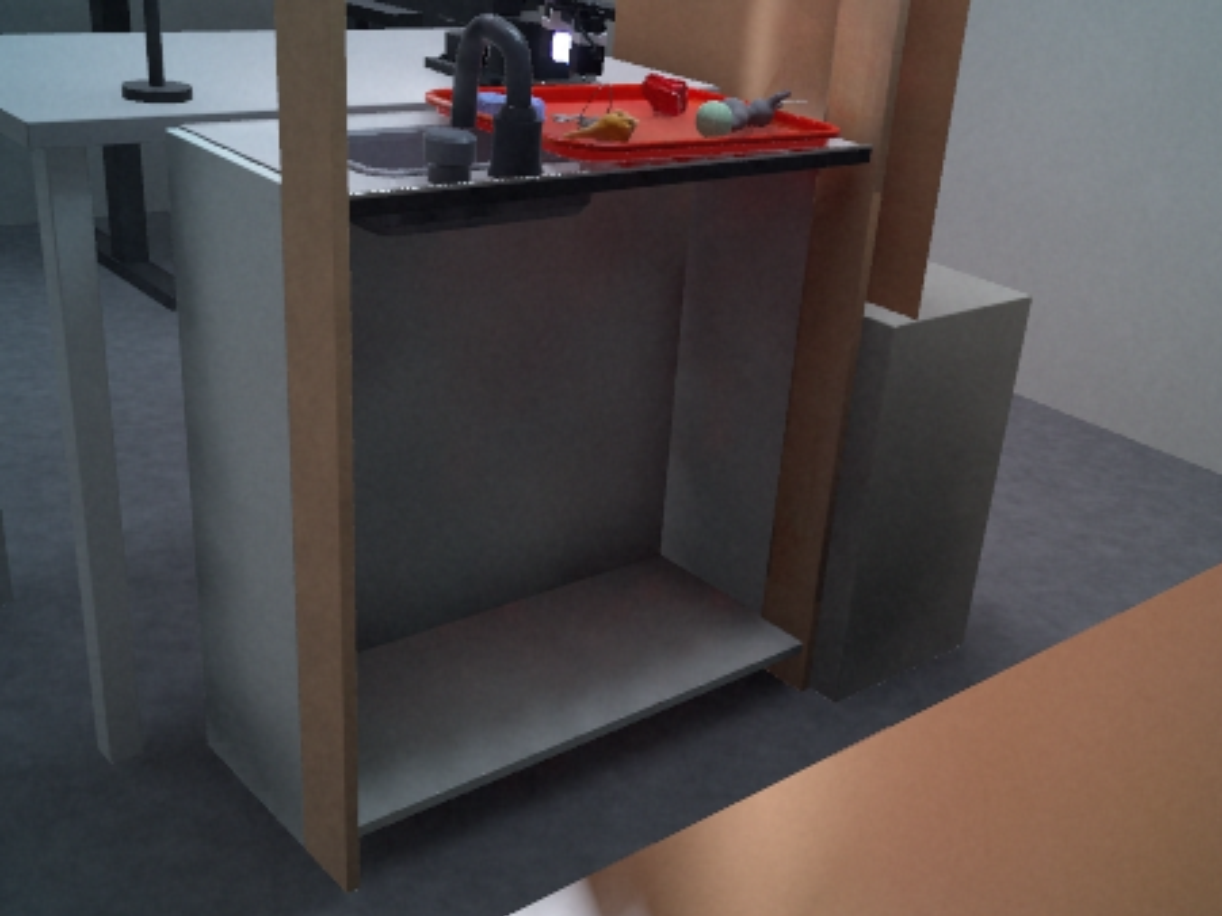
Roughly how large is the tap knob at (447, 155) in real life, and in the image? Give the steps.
Real size: about 4.8 cm
Edges: (422, 155), (476, 155)
Size in pixels = 476 - 422 = 54 px
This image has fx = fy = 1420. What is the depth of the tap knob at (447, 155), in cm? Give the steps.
Distance = focal length * real size / size in pixels = 1420 * 4.8 / 54 = 126.2 cm
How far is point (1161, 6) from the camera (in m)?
2.69
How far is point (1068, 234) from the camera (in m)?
2.95
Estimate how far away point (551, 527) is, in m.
1.95
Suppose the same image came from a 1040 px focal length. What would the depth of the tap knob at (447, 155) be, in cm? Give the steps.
Distance = focal length * real size / size in pixels = 1040 * 4.8 / 54 = 92.4 cm
